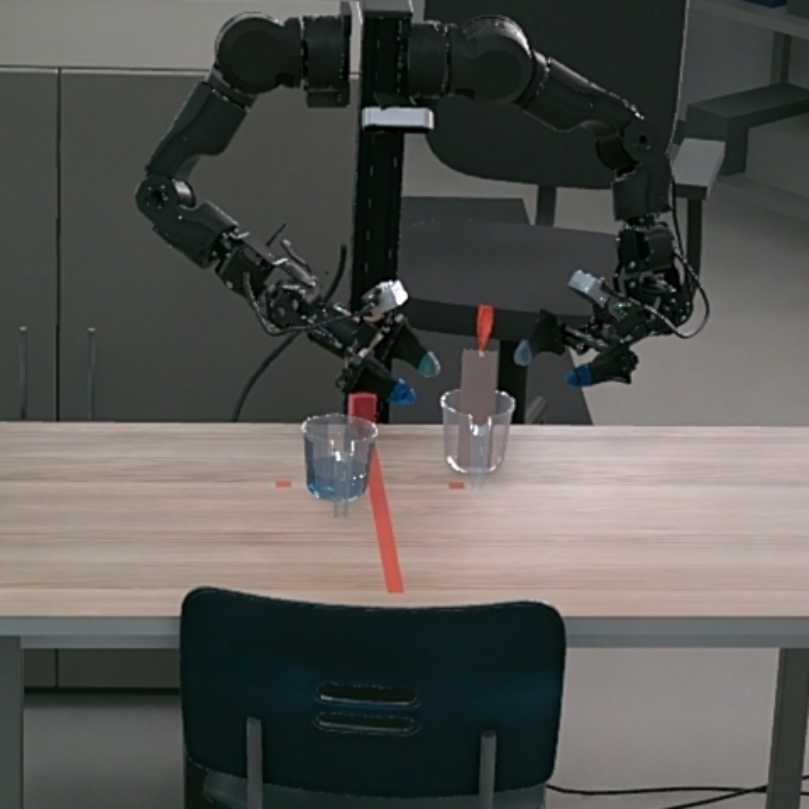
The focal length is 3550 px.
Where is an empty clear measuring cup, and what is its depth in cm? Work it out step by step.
Location: (461, 432)
Endpoints: (443, 438), (507, 441)
Size in the image = sqrt((507 - 443)^2 + (441 - 438)^2) = 64 px
Actual size: about 8.1 cm
Distance from the camera = focal length * actual size / size in the image = 3550 * 8.1 / 64 = 449.3 cm
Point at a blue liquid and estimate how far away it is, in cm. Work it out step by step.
Location: (334, 452)
Endpoints: (305, 459), (370, 471)
Size in the image = sqrt((370 - 305)^2 + (471 - 459)^2) = 66 px
Actual size: about 8.2 cm
Distance from the camera = focal length * actual size / size in the image = 3550 * 8.2 / 66 = 441.1 cm
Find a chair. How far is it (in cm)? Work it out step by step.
Location: (476, 745)
Endpoints: (206, 770), (553, 770)
Size in the image = 553 - 206 = 347 px
Actual size: about 40.9 cm
Distance from the camera = focal length * actual size / size in the image = 3550 * 40.9 / 347 = 418.4 cm
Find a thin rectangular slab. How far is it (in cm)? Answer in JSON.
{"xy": [476, 368], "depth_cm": 452.1}
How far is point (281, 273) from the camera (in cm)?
519.0
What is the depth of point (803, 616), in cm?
412.8
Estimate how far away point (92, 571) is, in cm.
417.2
